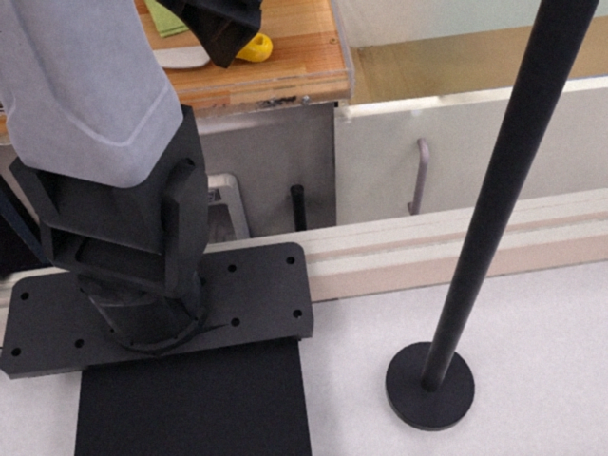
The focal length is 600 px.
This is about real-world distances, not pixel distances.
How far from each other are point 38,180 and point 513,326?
1.073 ft

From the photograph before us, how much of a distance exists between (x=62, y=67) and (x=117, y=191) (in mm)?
63

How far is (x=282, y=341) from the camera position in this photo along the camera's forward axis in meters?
0.386

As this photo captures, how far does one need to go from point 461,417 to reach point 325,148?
31.1 centimetres

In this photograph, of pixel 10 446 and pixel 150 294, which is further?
pixel 10 446

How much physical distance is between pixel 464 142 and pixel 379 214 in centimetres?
14.8

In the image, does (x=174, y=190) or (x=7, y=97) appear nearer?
(x=7, y=97)

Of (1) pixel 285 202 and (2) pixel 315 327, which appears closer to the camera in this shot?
(2) pixel 315 327

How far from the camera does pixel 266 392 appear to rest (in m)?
0.368

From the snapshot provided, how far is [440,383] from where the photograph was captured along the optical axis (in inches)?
15.19

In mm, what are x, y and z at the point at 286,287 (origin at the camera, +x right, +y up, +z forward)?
(-12, -39, 396)

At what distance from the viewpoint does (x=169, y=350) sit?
37.5 cm

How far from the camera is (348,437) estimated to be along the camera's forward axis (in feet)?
1.296

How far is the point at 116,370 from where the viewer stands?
38.4cm

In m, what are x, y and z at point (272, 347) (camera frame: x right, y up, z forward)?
(-0.020, -0.076, 0.385)

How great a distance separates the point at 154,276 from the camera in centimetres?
32.7

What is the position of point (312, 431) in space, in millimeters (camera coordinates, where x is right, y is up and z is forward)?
(5, -135, 398)

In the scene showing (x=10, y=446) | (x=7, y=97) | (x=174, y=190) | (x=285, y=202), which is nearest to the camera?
(x=7, y=97)

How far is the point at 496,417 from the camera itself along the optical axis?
39.7cm

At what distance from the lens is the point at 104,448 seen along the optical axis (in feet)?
1.170

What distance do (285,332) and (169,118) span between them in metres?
0.161

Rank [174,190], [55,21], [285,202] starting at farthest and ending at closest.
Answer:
[285,202]
[174,190]
[55,21]

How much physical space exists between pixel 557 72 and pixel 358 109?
0.448m
